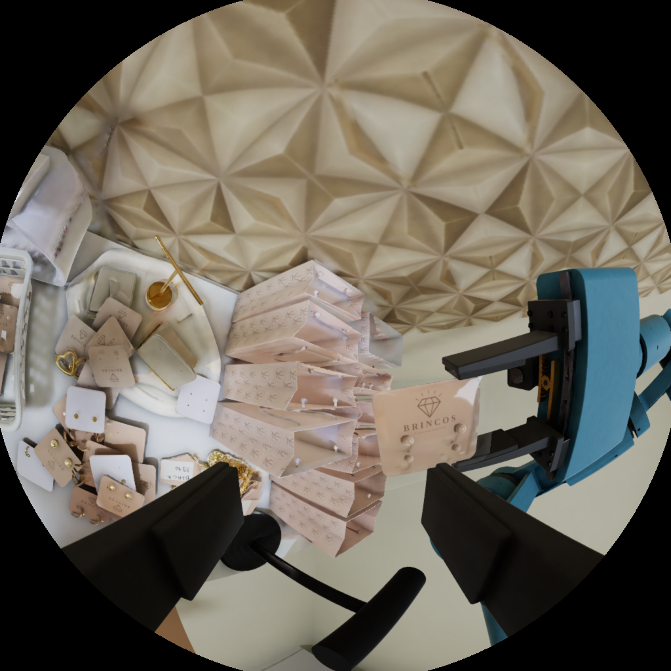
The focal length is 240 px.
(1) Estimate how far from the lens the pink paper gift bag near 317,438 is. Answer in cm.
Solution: ~28.8 cm
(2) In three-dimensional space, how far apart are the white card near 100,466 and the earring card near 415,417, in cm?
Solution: ~28.2 cm
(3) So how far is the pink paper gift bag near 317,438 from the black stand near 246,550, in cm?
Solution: ~22.3 cm
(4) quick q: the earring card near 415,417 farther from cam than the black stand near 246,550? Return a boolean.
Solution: false
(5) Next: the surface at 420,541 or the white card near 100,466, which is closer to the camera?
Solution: the white card near 100,466
